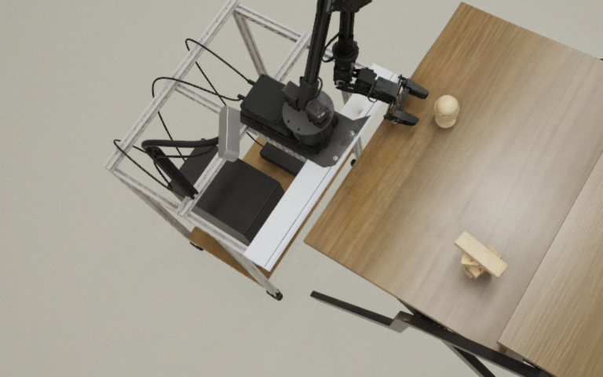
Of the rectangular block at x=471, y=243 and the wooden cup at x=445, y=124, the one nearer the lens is the rectangular block.
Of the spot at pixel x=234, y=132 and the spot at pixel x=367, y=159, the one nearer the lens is the spot at pixel x=234, y=132.
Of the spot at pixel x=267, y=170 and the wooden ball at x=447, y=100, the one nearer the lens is the wooden ball at x=447, y=100.
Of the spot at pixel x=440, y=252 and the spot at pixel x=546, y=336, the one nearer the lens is the spot at pixel x=546, y=336.
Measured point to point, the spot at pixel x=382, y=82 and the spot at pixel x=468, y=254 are 0.37 m apart.
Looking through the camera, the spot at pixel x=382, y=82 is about 1.29 m away.
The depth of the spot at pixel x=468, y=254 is 1.17 m.
